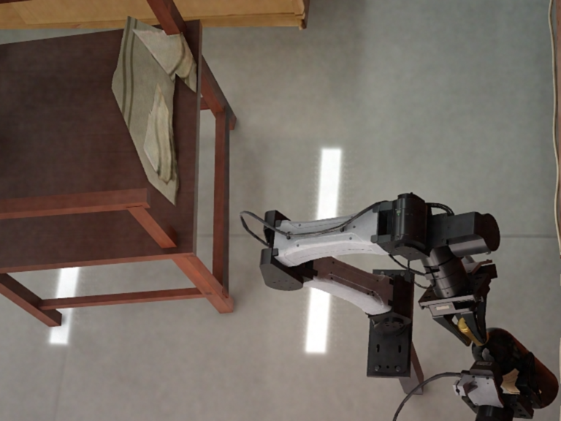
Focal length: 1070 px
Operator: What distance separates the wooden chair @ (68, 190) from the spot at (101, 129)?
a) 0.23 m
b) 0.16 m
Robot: b) 0.16 m
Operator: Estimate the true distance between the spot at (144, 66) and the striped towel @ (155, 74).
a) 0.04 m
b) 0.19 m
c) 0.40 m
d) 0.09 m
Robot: a) 0.04 m
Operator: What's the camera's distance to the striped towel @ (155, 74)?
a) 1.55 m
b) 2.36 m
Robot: b) 2.36 m
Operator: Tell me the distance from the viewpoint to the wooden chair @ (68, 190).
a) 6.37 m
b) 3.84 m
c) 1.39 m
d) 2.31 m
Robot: d) 2.31 m
